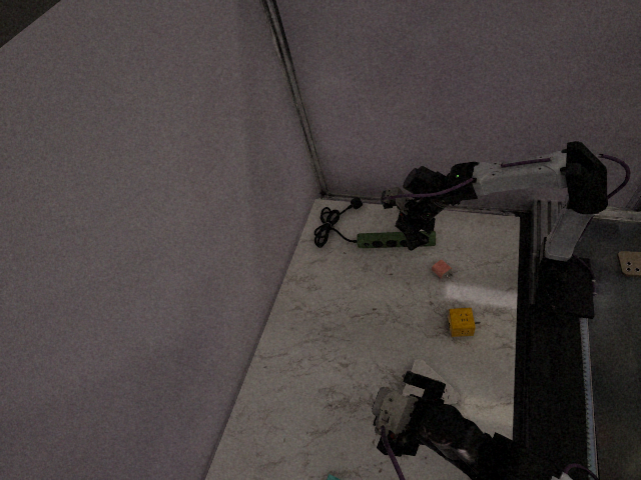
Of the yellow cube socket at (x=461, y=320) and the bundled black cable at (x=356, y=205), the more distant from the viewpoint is the bundled black cable.
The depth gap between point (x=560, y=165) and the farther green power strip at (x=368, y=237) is 51.4 centimeters.
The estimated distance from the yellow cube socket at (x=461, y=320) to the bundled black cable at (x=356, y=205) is 55.2 centimeters.
